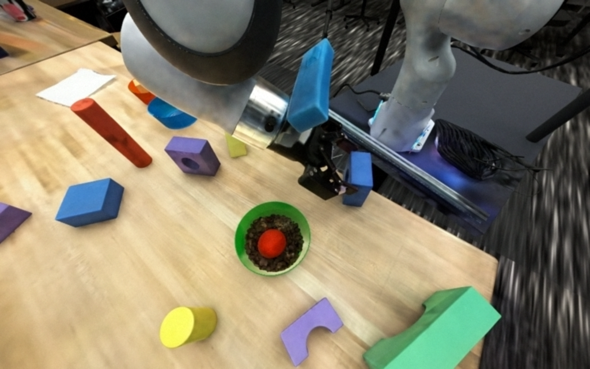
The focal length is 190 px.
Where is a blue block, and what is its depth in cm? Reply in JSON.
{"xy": [95, 203], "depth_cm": 35.4}
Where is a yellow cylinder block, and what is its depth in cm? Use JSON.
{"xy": [194, 320], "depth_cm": 22.6}
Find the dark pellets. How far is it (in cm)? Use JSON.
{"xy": [272, 266], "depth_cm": 30.6}
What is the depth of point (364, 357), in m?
0.251
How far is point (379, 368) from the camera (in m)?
0.203
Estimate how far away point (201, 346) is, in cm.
27.0
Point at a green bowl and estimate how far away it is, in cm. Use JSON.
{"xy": [278, 207], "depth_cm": 34.6}
